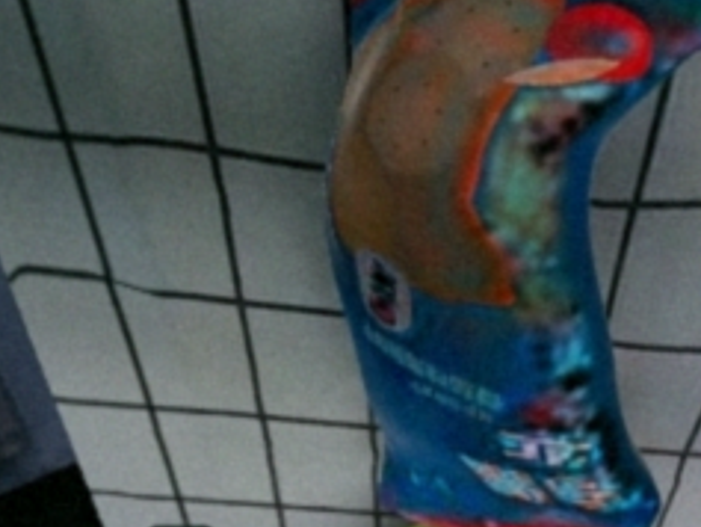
I need to know which of the blue snack bag at (542, 72) and the spot at (122, 451) is farther from the camera.
a: the blue snack bag at (542, 72) b: the spot at (122, 451)
-> b
I need to know which of the spot at (380, 134) and the spot at (34, 495) is farther from the camera.
a: the spot at (380, 134) b: the spot at (34, 495)
-> b
I need to know which of the spot at (202, 152) and the spot at (539, 223) is farther from the camera.
a: the spot at (202, 152) b: the spot at (539, 223)
-> a
Compute the depth of the spot at (690, 176) in camera coordinates.
a: 33 cm b: 62 cm c: 17 cm d: 117 cm
-> c
Let me check the distance from the spot at (122, 451) to the blue snack bag at (542, 72).
a: 22 cm b: 41 cm
-> a
How much distance lies between the spot at (34, 495) and the spot at (196, 19), point to point?
a: 52 cm b: 236 cm c: 111 cm d: 24 cm
-> a
How far does the camera sit from the spot at (196, 19)?
a: 39 cm b: 9 cm c: 19 cm
-> c
